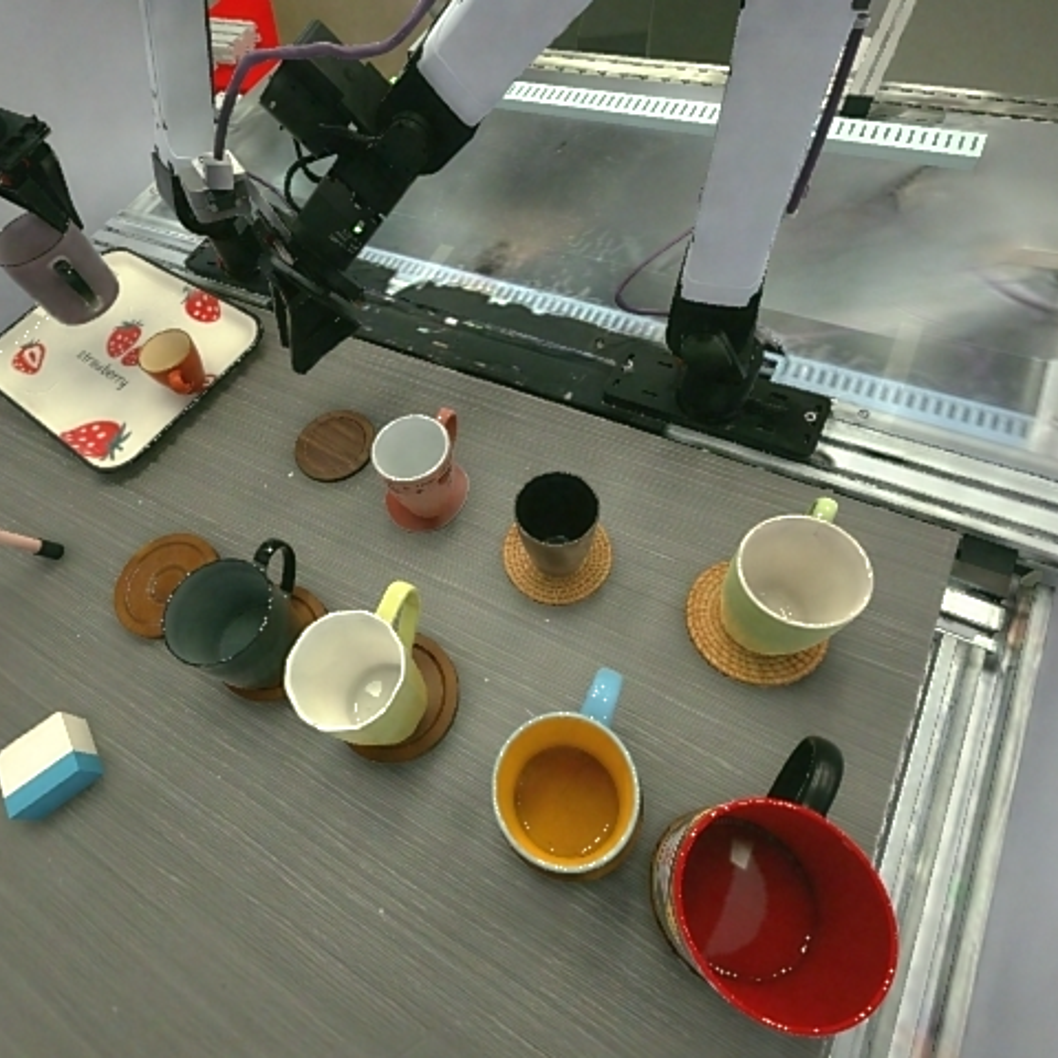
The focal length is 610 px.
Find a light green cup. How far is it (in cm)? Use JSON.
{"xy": [783, 560], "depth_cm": 46.8}
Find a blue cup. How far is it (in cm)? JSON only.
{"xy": [543, 792], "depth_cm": 45.2}
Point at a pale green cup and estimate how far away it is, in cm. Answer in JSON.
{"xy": [380, 704], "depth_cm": 50.1}
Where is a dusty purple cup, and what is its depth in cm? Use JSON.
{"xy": [23, 252], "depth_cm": 66.5}
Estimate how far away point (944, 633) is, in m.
0.484
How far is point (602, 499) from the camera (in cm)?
57.3
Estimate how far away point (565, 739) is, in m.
0.440
